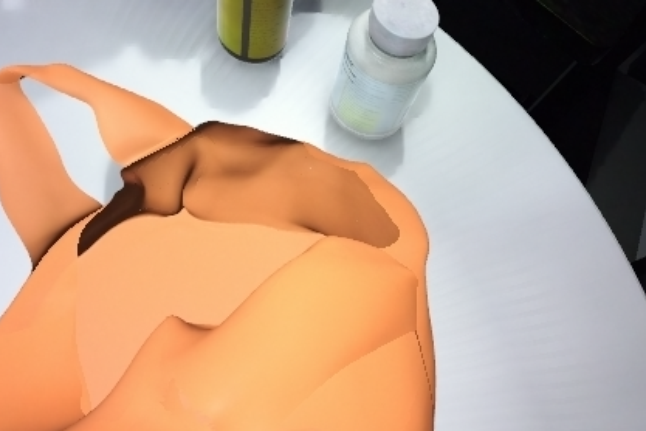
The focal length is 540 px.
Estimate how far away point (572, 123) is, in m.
1.88
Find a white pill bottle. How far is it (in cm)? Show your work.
Location: (372, 79)
Opposite edges: (339, 63), (416, 95)
Size in pixels = √((416 - 339)² + (95 - 63)²) = 83 px
Actual size ≈ 5.2 cm
Distance = focal length × actual size / size in pixels = 540 × 5.2 / 83 = 33.8 cm
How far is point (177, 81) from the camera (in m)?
0.37
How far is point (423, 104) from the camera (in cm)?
40.5
